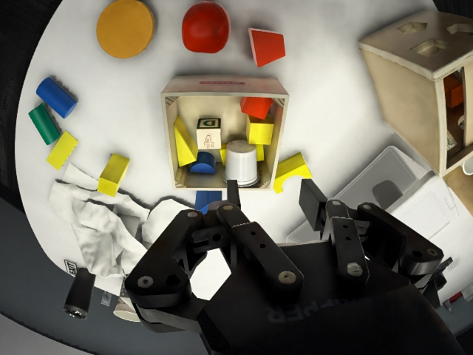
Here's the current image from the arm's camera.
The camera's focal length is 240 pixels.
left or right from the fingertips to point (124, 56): left
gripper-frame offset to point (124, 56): left 6 in, up 5 in, forward 5 in
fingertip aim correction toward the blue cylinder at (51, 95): left 10 in, up 3 in
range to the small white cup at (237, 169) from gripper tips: 5 in
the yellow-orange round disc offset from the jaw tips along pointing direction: 4 in
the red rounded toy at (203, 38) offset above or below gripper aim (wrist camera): up 5 in
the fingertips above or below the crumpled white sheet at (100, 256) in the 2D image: above
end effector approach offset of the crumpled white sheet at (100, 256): 6 in
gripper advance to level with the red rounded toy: 3 in
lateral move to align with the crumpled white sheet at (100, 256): left 11 in
